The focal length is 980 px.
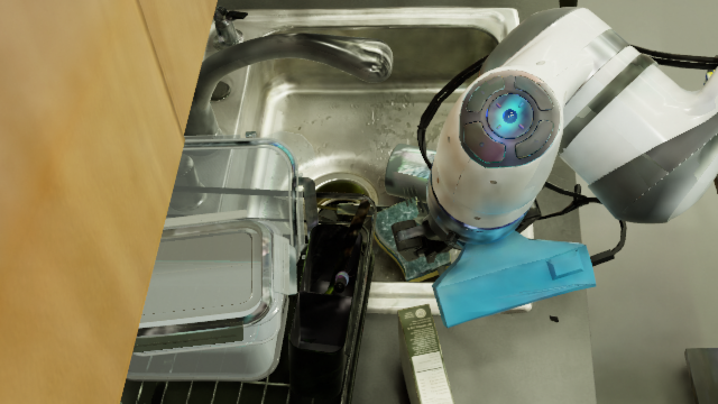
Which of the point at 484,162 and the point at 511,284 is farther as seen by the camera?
the point at 511,284

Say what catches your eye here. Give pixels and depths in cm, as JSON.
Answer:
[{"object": "tap spout", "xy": [315, 47], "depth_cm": 115.0}, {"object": "dark utensil", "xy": [364, 209], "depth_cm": 101.2}]

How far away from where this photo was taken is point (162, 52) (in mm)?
591

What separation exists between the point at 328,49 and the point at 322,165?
0.344 metres

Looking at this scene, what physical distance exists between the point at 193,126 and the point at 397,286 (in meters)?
0.354

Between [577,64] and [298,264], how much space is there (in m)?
0.523

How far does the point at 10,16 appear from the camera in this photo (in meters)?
0.392

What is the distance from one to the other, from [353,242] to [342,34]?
0.544 m

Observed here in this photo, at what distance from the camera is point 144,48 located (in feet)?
1.813

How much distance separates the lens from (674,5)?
2741 mm

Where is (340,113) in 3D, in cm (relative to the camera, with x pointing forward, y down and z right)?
(152.4, -13.7, -2.9)

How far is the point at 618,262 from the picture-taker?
7.214ft

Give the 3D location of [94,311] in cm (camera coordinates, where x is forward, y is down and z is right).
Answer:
(47.7, 5.3, -12.9)

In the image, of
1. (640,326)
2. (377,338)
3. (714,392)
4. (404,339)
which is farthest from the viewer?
(640,326)

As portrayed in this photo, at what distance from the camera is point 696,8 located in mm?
2724

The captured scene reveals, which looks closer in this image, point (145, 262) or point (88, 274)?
point (88, 274)

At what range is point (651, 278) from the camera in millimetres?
2162

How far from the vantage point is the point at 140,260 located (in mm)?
544
